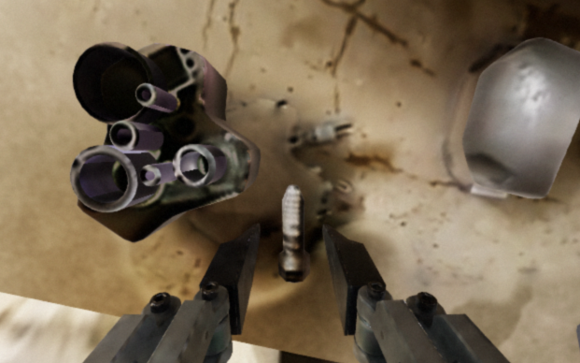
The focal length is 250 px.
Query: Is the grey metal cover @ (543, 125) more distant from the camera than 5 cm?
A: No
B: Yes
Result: B: Yes
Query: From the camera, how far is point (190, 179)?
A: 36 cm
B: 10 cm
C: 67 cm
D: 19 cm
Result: B: 10 cm
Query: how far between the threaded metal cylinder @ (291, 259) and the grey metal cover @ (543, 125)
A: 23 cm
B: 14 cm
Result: B: 14 cm
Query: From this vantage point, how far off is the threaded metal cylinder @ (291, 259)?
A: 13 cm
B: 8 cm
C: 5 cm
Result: A: 13 cm
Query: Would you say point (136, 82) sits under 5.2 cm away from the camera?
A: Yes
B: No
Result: B: No
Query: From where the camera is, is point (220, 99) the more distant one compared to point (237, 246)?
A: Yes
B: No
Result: A: Yes
